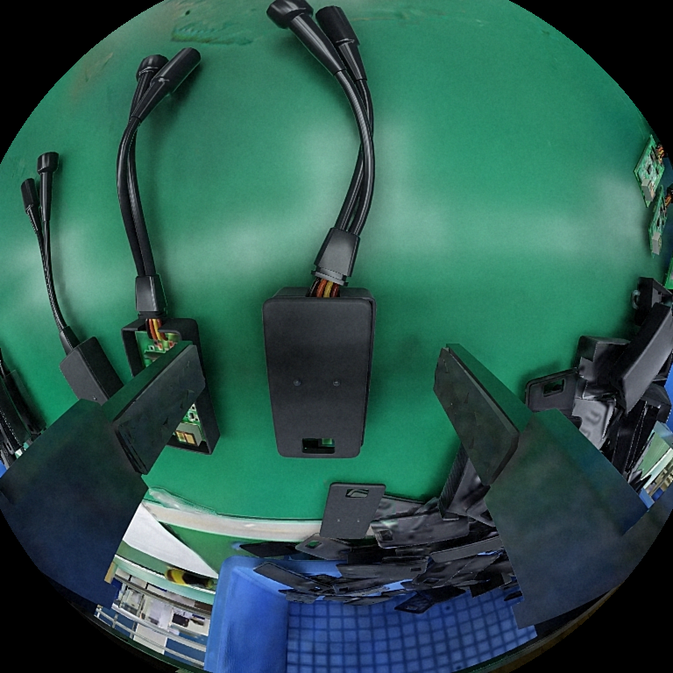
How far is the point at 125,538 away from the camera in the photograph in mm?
246

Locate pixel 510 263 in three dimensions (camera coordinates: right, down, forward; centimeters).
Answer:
(7.5, -3.1, 9.2)

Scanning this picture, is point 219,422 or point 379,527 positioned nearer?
point 219,422

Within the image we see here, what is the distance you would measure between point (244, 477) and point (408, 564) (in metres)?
0.13

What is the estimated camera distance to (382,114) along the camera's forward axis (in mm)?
70

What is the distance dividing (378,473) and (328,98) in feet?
0.60

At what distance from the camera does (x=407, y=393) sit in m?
0.12

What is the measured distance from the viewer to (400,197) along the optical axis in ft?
0.27

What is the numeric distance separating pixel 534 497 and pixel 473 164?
107 millimetres

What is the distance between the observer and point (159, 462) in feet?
0.46

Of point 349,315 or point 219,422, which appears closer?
point 349,315

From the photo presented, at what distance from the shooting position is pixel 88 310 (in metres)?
0.10

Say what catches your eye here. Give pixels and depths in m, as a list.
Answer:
- black housing cover (303, 329): 0.082 m
- electronic component (152, 293): 0.082 m
- yellow black screwdriver (187, 581): 0.270 m

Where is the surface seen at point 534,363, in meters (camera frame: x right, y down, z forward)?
(0.106, 0.014, 0.111)

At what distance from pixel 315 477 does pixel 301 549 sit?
0.331ft

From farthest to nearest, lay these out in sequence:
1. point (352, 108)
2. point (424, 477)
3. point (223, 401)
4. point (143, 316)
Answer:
point (424, 477) > point (223, 401) > point (143, 316) > point (352, 108)

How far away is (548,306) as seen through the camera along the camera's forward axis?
99 mm

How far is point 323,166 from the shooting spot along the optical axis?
0.258ft
